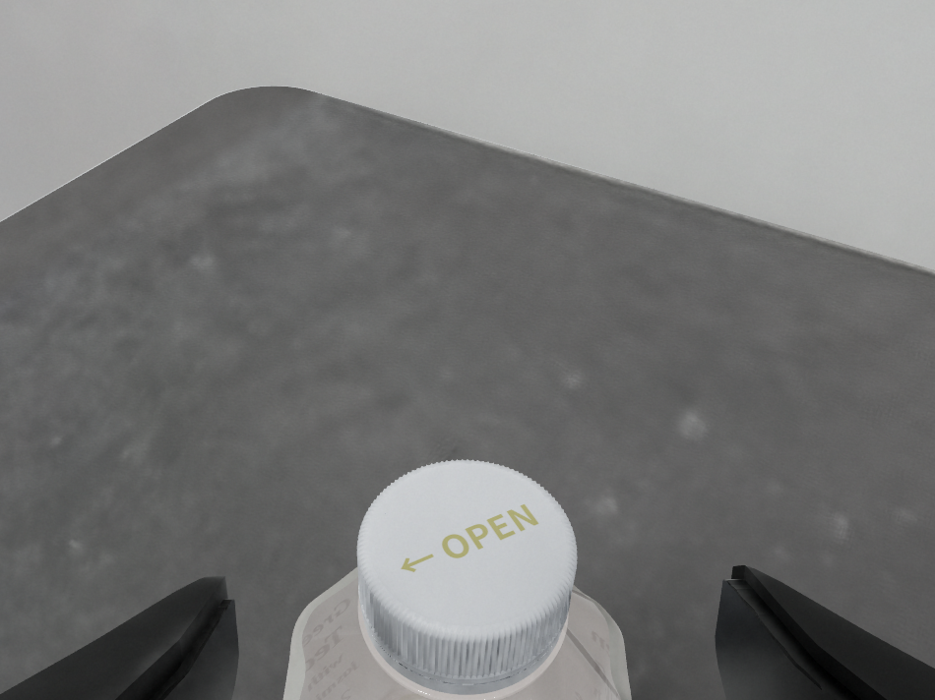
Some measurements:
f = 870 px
How should I move, left or right, to get my gripper in line with point column 887, row 404?
A: left
B: right
Answer: B
How should I move, left or right, to get my gripper in line with point column 87, row 608?
A: right
B: left
Answer: B
How should I move, left or right, to get my gripper in line with point column 932, row 490?
A: right
B: left
Answer: A
How far ahead of the fingertips, in the direction they point, is point column 932, row 490?
A: 117 centimetres
B: 57 centimetres
C: 237 centimetres
D: 28 centimetres
Answer: D
